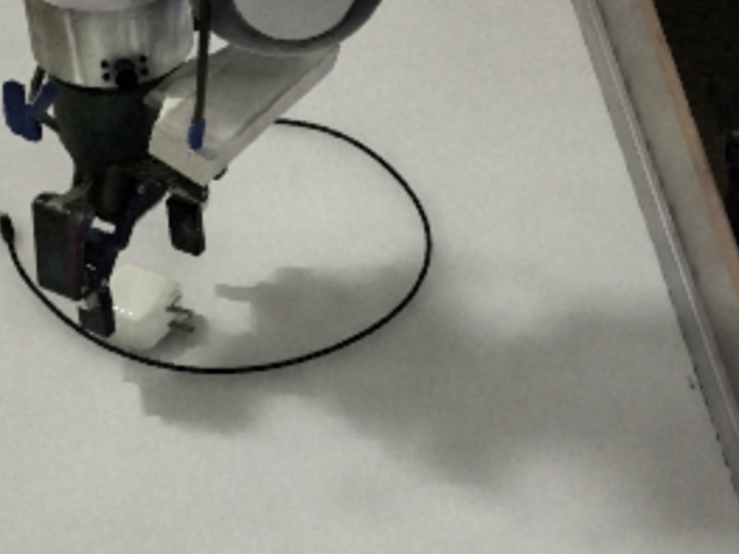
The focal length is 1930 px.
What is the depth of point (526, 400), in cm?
115.3
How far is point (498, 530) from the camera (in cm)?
107.4
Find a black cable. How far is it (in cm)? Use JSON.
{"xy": [7, 234], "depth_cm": 124.7}
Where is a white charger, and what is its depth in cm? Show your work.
Location: (139, 296)
Edges: (151, 272), (151, 345)
Apparent size = 345 - 272 = 73 px
Real size ~ 4.6 cm
Distance from the camera = focal length * real size / apparent size = 1930 * 4.6 / 73 = 121.6 cm
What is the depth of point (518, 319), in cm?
120.8
